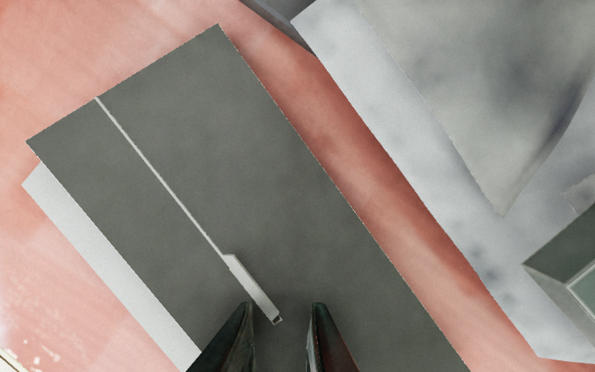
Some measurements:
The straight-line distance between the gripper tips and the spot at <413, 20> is ninety-seven millimetres.
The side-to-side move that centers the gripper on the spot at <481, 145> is fifty-nine millimetres to the right.
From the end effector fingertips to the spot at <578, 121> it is one hundred eleven millimetres.
